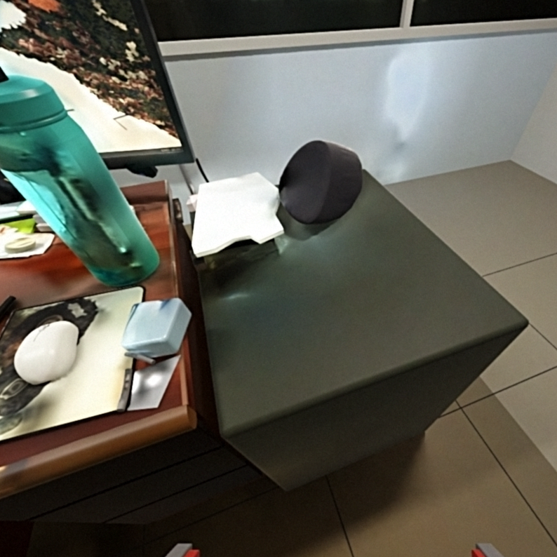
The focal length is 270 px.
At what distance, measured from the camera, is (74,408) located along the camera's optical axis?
1.233 feet

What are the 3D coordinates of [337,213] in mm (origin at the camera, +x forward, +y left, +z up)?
(698, -179, 142)

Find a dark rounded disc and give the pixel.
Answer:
[328,172]

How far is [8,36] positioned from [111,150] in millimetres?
175

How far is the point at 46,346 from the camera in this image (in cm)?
42.3

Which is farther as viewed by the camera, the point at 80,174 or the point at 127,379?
the point at 80,174

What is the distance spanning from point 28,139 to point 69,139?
0.039 m

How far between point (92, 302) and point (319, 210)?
474 mm

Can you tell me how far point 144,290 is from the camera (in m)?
0.534

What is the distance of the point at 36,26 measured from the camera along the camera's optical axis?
623 millimetres

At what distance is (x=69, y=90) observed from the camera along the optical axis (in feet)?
2.184

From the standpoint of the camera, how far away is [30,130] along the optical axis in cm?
42.4

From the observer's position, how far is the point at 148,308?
1.447 ft

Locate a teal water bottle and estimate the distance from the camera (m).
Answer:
[43,175], 0.441 m

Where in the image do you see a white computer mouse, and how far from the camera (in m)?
(31, 362), 0.411 m

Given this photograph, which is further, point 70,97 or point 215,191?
point 215,191

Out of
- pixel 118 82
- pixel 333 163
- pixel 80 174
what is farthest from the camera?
pixel 333 163

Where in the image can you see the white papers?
[248, 196]

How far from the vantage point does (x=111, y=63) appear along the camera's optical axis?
2.108 feet

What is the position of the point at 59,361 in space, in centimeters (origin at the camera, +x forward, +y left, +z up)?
(41.9, 28.1, -13.1)

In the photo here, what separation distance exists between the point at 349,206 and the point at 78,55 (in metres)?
0.573
